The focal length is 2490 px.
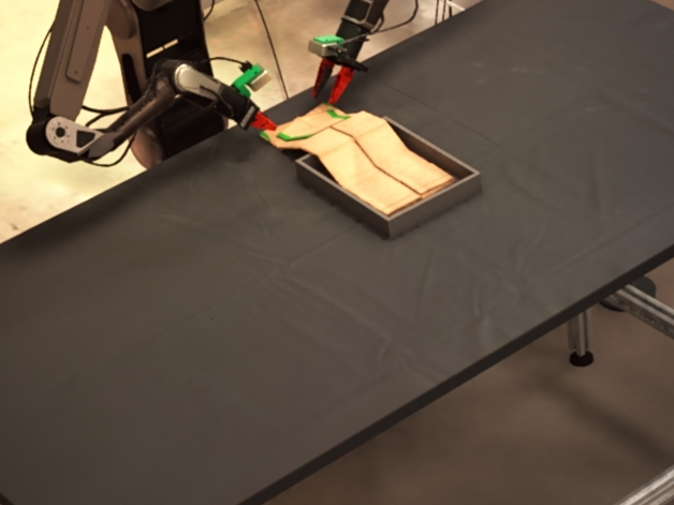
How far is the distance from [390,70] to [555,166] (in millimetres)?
495

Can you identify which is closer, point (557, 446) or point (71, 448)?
point (71, 448)

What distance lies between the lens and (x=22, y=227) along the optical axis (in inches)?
246.31

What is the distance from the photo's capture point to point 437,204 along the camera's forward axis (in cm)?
445.9

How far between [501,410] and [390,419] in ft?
4.806

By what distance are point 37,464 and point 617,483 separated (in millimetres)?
1630

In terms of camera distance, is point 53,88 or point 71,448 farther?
point 53,88

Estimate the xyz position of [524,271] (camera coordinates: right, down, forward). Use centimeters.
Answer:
(32.3, 3.3, 430.0)

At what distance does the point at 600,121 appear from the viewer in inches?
183.76

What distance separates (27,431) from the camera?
407.7cm

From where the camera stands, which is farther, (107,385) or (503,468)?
(503,468)

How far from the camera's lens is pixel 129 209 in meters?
4.588

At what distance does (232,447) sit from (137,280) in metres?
0.521

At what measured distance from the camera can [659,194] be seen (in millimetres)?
4450

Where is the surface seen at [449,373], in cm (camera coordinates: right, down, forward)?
(18.4, 19.9, 408.8)

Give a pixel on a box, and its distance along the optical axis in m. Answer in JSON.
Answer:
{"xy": [314, 169], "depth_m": 4.560}

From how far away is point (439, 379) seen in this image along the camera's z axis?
13.381ft

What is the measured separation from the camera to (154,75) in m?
4.534
